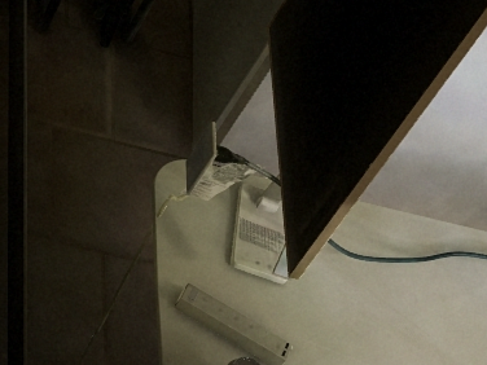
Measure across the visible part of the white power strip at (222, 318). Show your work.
Physical size ≈ 20.2 cm
Edges: (180, 294), (287, 357)
Size in the image = sqrt((287 - 180)^2 + (357 - 294)^2) = 124 px
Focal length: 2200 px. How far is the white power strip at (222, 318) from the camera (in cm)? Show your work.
Distance = focal length * physical size / size in the image = 2200 * 20.2 / 124 = 358.4 cm
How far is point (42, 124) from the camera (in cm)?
468.0
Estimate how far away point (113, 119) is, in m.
4.788
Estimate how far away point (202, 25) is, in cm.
499.1
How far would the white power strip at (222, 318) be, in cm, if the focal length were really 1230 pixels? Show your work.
Distance = focal length * physical size / size in the image = 1230 * 20.2 / 124 = 200.4 cm
